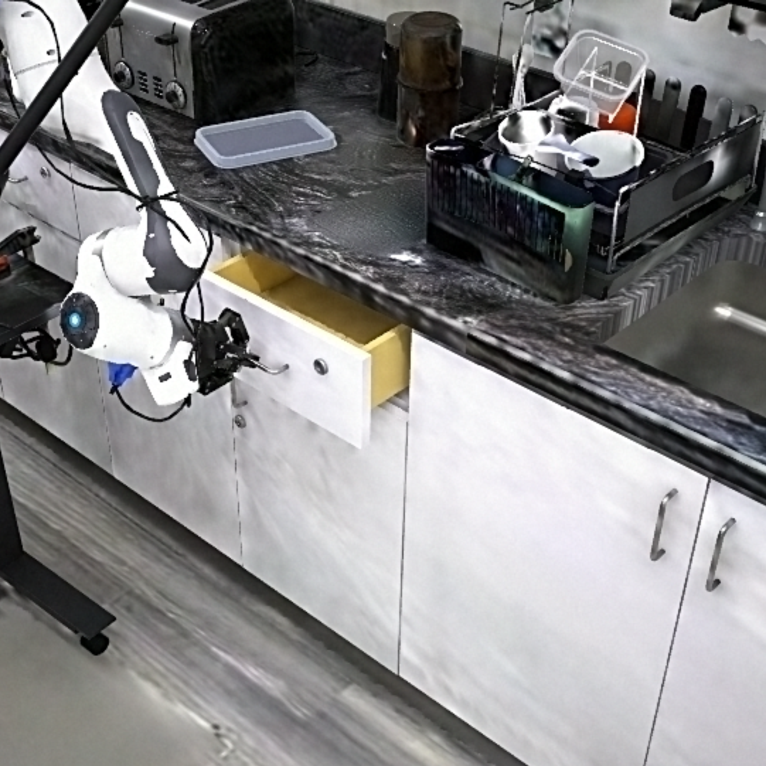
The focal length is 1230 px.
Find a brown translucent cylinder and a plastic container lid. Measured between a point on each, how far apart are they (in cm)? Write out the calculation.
Brown translucent cylinder: at (439, 95), depth ~ 204.6 cm
Plastic container lid: at (303, 126), depth ~ 217.5 cm
Difference in the image plane ~ 23.2 cm
Depth difference = 217.5 - 204.6 = 12.9 cm
Distance = sqrt(difference in the image plane**2 + depth difference**2) = sqrt(23.2**2 + 12.9**2) = 26.5 cm
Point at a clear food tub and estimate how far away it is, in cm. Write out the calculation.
Pixel: (610, 72)
Edges: (561, 56), (635, 86)
Span in pixels = sqrt((635 - 561)**2 + (86 - 56)**2) = 80 px
Real span ~ 11.1 cm
Depth = focal length * real span / span in pixels = 1230 * 11.1 / 80 = 170.7 cm
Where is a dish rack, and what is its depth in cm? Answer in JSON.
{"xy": [712, 187], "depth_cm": 180.4}
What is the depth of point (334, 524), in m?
2.09
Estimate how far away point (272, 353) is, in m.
1.82
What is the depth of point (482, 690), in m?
2.00
